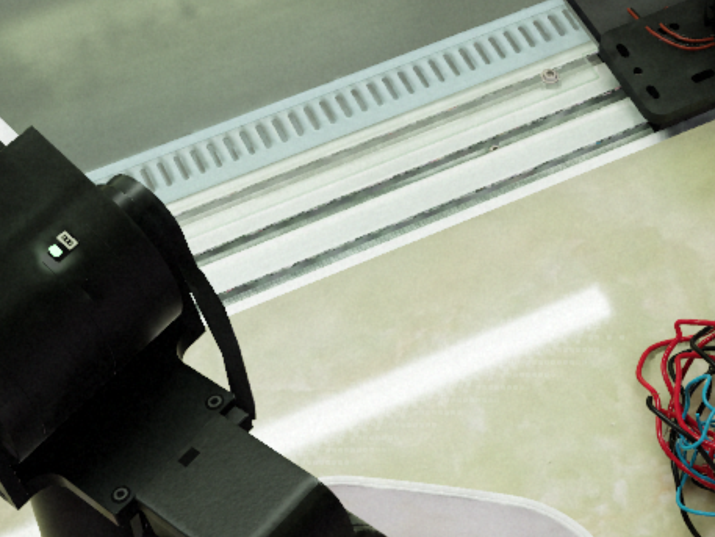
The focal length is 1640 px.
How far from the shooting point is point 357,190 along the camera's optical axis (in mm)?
994

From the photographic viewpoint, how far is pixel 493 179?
1.002 metres

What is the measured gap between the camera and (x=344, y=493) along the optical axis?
0.693 metres

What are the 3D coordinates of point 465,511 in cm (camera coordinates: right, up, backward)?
(4.5, -10.0, -69.5)

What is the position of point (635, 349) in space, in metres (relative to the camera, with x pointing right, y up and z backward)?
(0.158, -0.046, -0.946)

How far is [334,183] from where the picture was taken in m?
0.995

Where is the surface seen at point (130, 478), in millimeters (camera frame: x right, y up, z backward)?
(-65, -59, -471)

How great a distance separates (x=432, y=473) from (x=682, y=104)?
28.5 cm

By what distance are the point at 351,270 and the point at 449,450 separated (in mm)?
123

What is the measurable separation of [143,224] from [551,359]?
497 millimetres

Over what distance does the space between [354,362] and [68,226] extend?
0.484 m

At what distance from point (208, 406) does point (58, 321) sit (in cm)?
5.5

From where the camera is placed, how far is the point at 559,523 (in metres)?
0.686

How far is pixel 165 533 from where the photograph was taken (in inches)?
18.59

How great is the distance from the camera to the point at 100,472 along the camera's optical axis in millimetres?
475

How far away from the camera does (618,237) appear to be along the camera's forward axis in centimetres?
98.2

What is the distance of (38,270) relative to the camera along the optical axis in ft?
1.490
